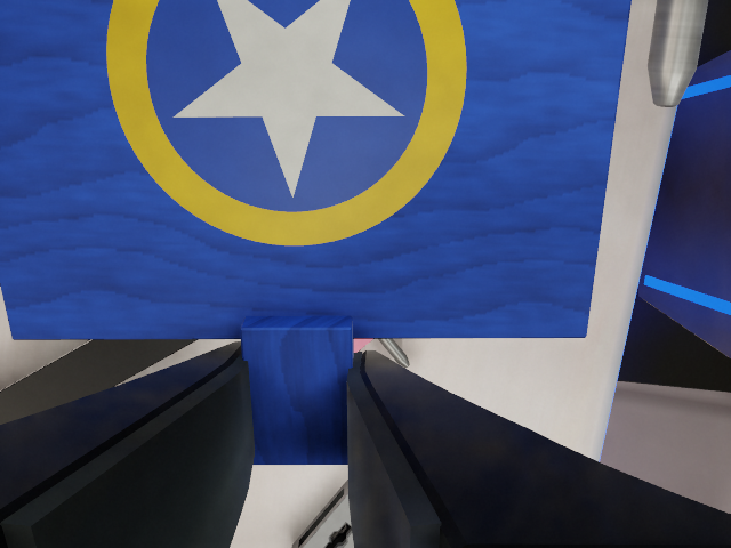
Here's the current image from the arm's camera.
Estimate the camera's range to the spot at <396, 99>. In cm, please. Round it. Reply in plain English.
Answer:
9 centimeters, roughly.
Estimate the distance from the camera to the spot at <572, 312>. In cm, please. Round it. Reply in plain English.
Answer:
I'd say 10 centimeters.
camera to the spot at <497, 325> distance pls
In cm, please. Round it. Reply in plain English.
Answer:
About 10 centimeters from the camera.
How far off is the spot at <350, 31> from whoever took this picture (cm)? Round it. Reply in plain English.
Answer:
9 centimeters or so.
What's the camera depth reading for the spot at <471, 435> (cm)? Round it. Reply in plain English.
Answer:
Roughly 7 centimeters.
Depth to the spot at <486, 136>, please. In cm, please. Round it. Reply in plain English.
Answer:
It's roughly 9 centimeters from the lens.
